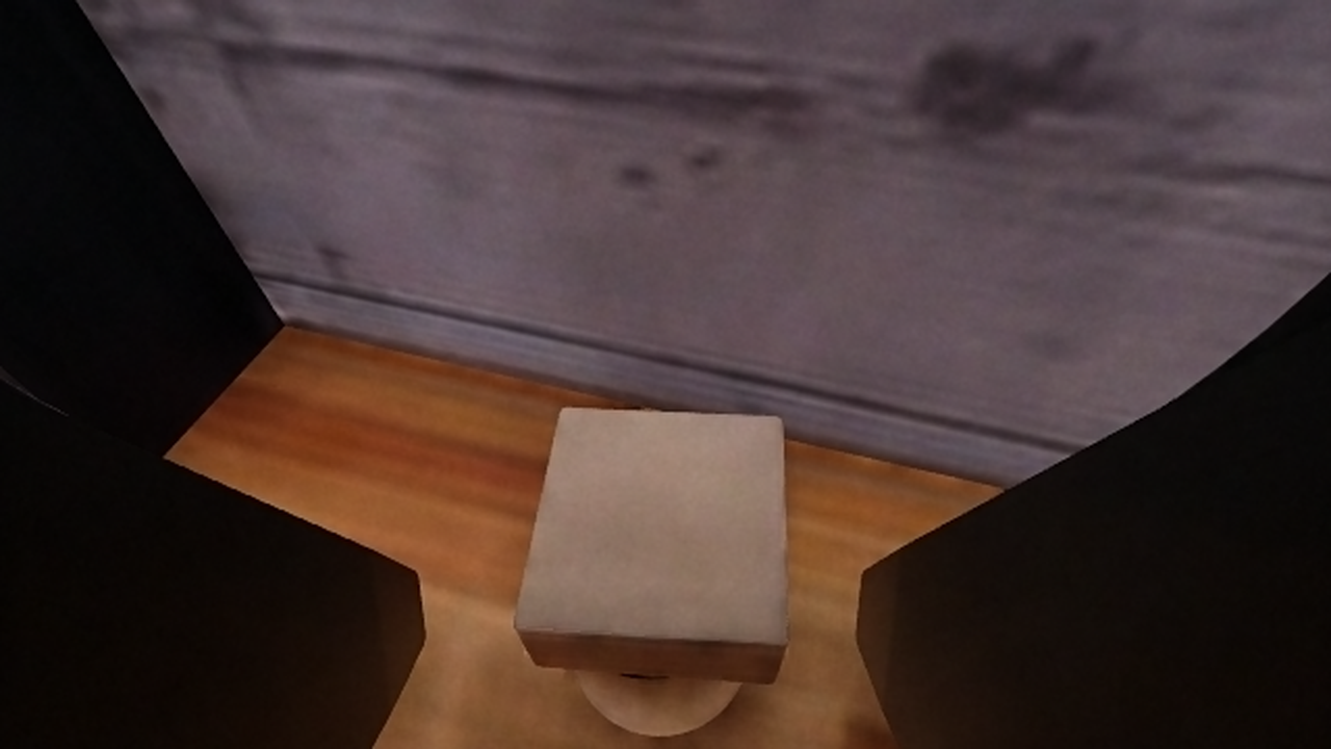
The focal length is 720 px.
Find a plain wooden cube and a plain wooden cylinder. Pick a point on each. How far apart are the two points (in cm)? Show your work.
Plain wooden cube: pixel (681, 533), depth ≈ 8.0 cm
Plain wooden cylinder: pixel (654, 704), depth ≈ 9.2 cm
Offset in the image plane ≈ 2.5 cm
Depth offset = 9.2 - 8.0 = 1.2 cm
Total distance = √(offset in the image plane² + depth offset²) = √(2.5² + 1.2²) = 2.8 cm
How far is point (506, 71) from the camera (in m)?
0.093
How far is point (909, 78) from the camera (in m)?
0.079
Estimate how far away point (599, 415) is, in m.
0.090
